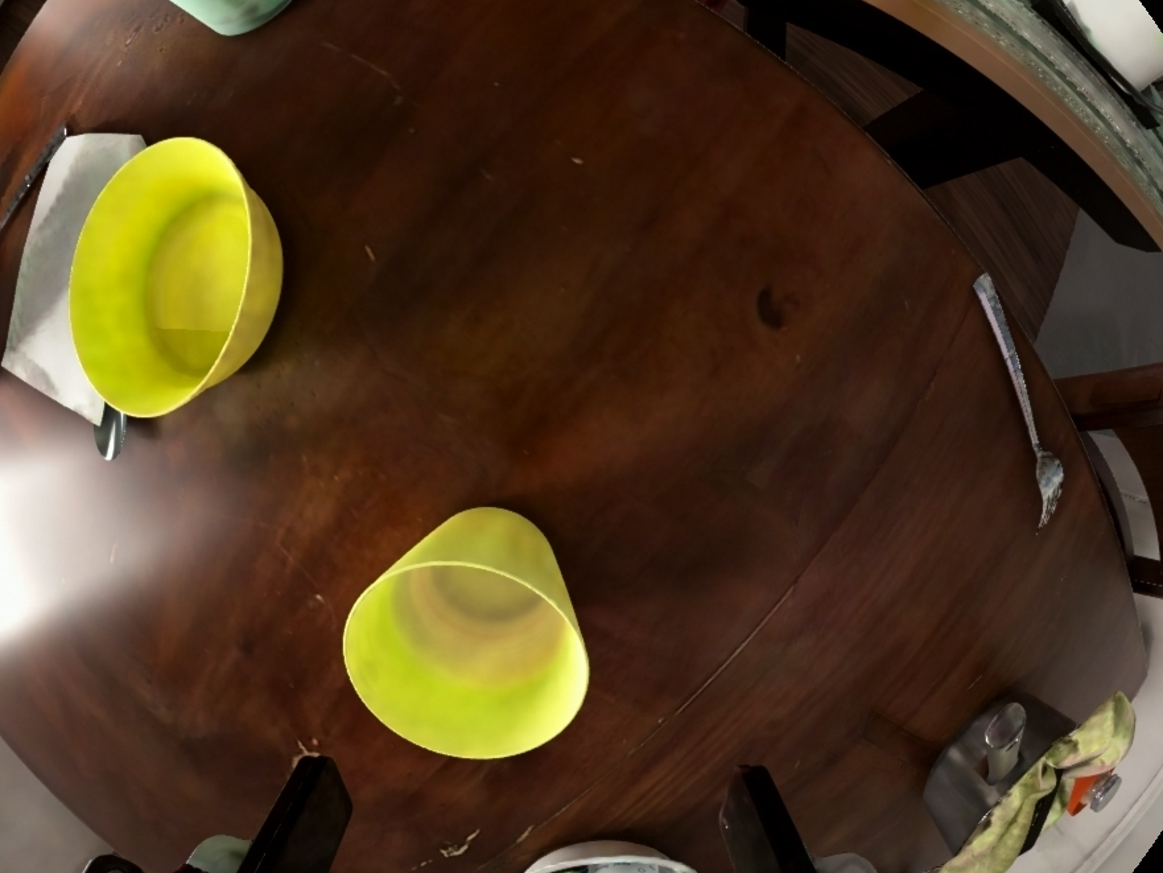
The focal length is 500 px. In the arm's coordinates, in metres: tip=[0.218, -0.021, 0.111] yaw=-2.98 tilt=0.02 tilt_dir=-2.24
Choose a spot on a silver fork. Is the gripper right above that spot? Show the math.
Silver fork: at (1051, 464)
Spot straight below the gripper: (540, 562)
Gap right in the image ≈ 0.318 m
Gap up in the image ≈ 0.038 m
Image right, in the arm's axes = (cos(yaw), sin(yaw)) = (cos(-2.98), sin(-2.98)) = (-0.987, -0.161)
Image up, in the arm's axes = (-sin(yaw), cos(yaw)) = (0.161, -0.987)
Move = gap right × image right + gap up × image up = 0.318 × (-0.987, -0.161) + 0.038 × (0.161, -0.987) = (-0.308, -0.089) m
Target = tip + move = (0.218, -0.021) + (-0.308, -0.089) = (-0.090, -0.110) m
Distance to move = √((-0.308)² + (-0.089)²) = 0.321 m
Lined up (within 0.02 m)? 0.321 ≥ 0.02, so no
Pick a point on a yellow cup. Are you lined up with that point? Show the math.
Yellow cup: at (442, 626)
Spot straight below the gripper: (540, 562)
Gap right in the image ≈ -0.042 m
Gap up in the image ≈ -0.023 m
Image right, in the arm's axes = (cos(yaw), sin(yaw)) = (cos(-2.98), sin(-2.98)) = (-0.987, -0.161)
Image up, in the arm's axes = (-sin(yaw), cos(yaw)) = (0.161, -0.987)
Move = gap right × image right + gap up × image up = -0.042 × (-0.987, -0.161) + (-0.023) × (0.161, -0.987) = (0.038, 0.029) m
Target = tip + move = (0.218, -0.021) + (0.038, 0.029) = (0.256, 0.008) m
Distance to move = √(0.038² + 0.029²) = 0.048 m
Lined up (within 0.02 m)? 0.048 ≥ 0.02, so no
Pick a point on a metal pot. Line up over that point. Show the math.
Metal pot: at (997, 766)
Spot straight below the gripper: (540, 562)
Gap right in the image ≈ 0.243 m
Gap up in the image ≈ -0.112 m
Image right, in the arm's axes = (cos(yaw), sin(yaw)) = (cos(-2.98), sin(-2.98)) = (-0.987, -0.161)
Image up, in the arm's axes = (-sin(yaw), cos(yaw)) = (0.161, -0.987)
Move = gap right × image right + gap up × image up = 0.243 × (-0.987, -0.161) + (-0.112) × (0.161, -0.987) = (-0.258, 0.071) m
Target = tip + move = (0.218, -0.021) + (-0.258, 0.071) = (-0.040, 0.050) m
Distance to move = √((-0.258)² + 0.071²) = 0.268 m
Lined up to begin with (within 0.02 m)? 0.268 ≥ 0.02, so no
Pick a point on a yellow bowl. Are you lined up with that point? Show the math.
Yellow bowl: at (198, 270)
Spot straight below the gripper: (540, 562)
Gap right in the image ≈ -0.170 m
Gap up in the image ≈ 0.141 m
Image right, in the arm's axes = (cos(yaw), sin(yaw)) = (cos(-2.98), sin(-2.98)) = (-0.987, -0.161)
Image up, in the arm's axes = (-sin(yaw), cos(yaw)) = (0.161, -0.987)
Move = gap right × image right + gap up × image up = -0.170 × (-0.987, -0.161) + 0.141 × (0.161, -0.987) = (0.190, -0.112) m
Target = tip + move = (0.218, -0.021) + (0.190, -0.112) = (0.408, -0.133) m
Distance to move = √(0.190² + (-0.112)²) = 0.221 m
Lined up (within 0.02 m)? 0.221 ≥ 0.02, so no
